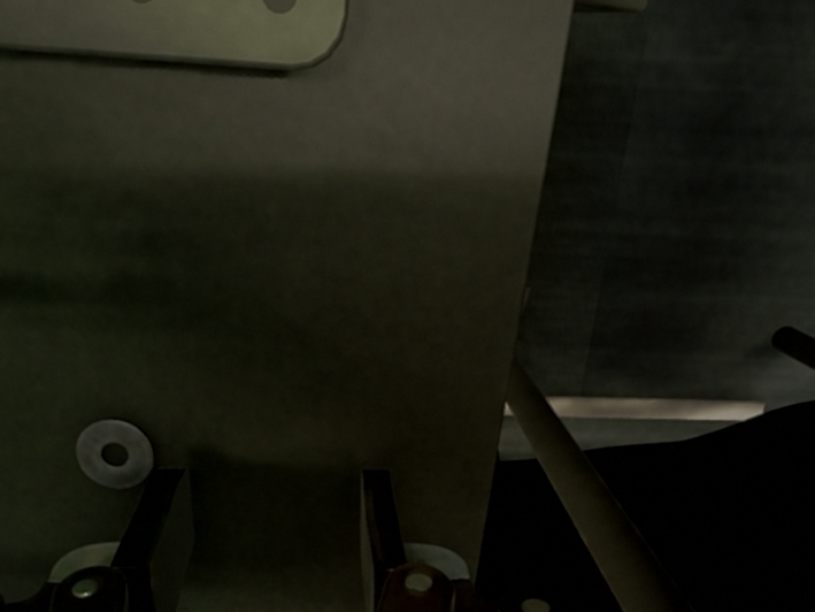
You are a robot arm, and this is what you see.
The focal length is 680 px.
**Question:** How much is the width of the washer at (x=110, y=428)?
A) 8 centimetres B) 5 centimetres C) 2 centimetres D) 3 centimetres
**Answer:** C) 2 centimetres

**Question:** How far does the washer at (x=110, y=428) lie from the point of view of this shot?
A) 28 centimetres B) 10 centimetres C) 17 centimetres
**Answer:** C) 17 centimetres

